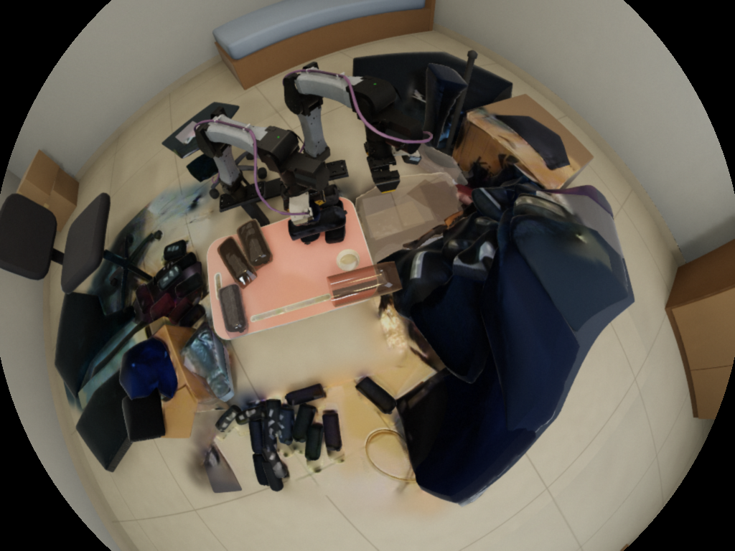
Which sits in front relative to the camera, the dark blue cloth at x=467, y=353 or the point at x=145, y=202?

the dark blue cloth at x=467, y=353

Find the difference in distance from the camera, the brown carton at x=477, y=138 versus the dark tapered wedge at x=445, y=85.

25.2 cm

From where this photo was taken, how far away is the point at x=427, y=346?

98.8 cm

